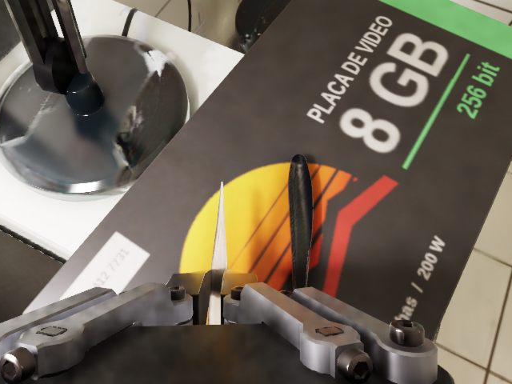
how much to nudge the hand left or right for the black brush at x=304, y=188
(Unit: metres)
Right: 0.044 metres

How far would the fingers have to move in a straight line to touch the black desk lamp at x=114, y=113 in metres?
0.186 metres

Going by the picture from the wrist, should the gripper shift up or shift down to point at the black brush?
Up

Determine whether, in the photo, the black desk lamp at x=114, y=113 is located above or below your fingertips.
Above

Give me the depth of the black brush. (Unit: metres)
0.217 metres

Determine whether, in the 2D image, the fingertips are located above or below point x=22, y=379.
Above

